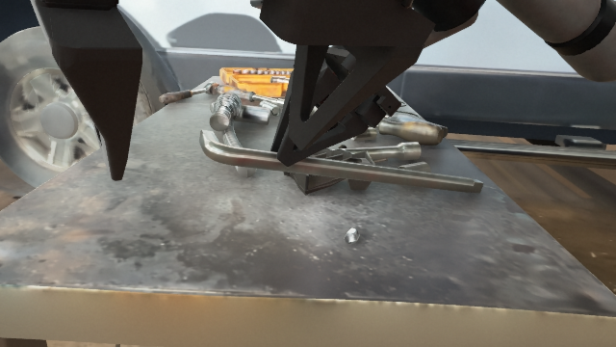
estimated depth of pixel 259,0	31.8 centimetres
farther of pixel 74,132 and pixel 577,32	pixel 74,132
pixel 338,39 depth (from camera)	14.6 centimetres
